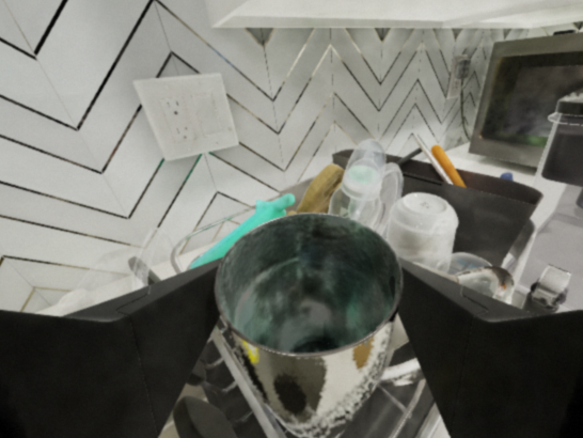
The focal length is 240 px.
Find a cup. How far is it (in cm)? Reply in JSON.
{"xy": [336, 321], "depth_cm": 15.5}
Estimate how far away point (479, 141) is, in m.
0.760
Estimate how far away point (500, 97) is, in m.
0.678
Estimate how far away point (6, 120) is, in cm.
30.0
